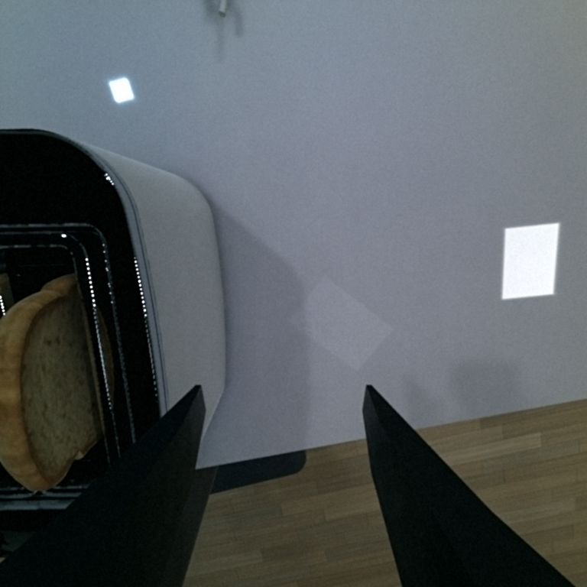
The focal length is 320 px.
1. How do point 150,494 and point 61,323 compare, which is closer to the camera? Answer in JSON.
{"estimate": "point 150,494"}
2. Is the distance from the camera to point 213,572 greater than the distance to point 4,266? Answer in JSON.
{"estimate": true}
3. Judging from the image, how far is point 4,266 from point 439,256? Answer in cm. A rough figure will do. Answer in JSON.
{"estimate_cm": 36}
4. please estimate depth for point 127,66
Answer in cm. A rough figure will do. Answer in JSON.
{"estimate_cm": 30}
